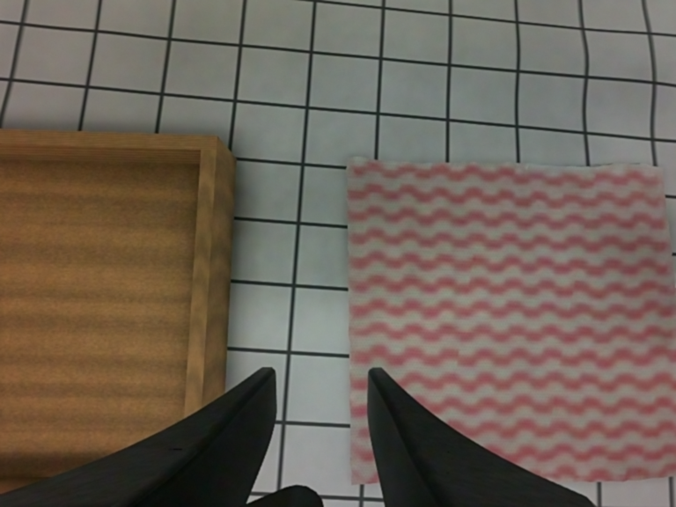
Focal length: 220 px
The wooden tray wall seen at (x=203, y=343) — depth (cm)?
11.1 centimetres
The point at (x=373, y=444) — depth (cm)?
7.9 centimetres
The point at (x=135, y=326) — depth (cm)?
12.7 centimetres
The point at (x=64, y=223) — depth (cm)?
13.0 centimetres
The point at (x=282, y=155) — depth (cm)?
14.6 centimetres
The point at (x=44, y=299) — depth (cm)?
12.6 centimetres
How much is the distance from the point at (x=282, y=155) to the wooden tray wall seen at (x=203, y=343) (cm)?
11.8 centimetres
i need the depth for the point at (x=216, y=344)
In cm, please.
12.3 centimetres
